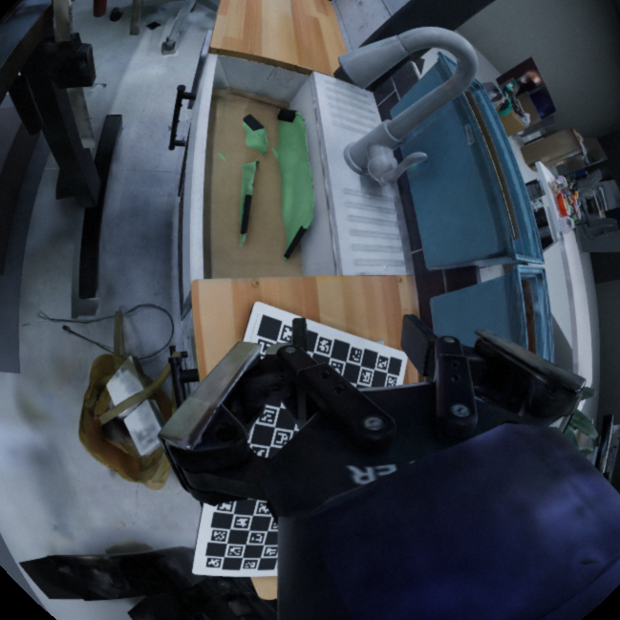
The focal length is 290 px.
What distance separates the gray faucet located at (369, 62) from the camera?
approximately 16.9 cm
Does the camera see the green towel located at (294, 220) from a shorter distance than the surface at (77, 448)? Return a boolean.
true
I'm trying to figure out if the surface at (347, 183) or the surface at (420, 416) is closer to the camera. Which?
the surface at (420, 416)
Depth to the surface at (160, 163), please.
approximately 74.5 cm
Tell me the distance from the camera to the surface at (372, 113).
approximately 38.2 cm
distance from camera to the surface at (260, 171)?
approximately 38.1 cm
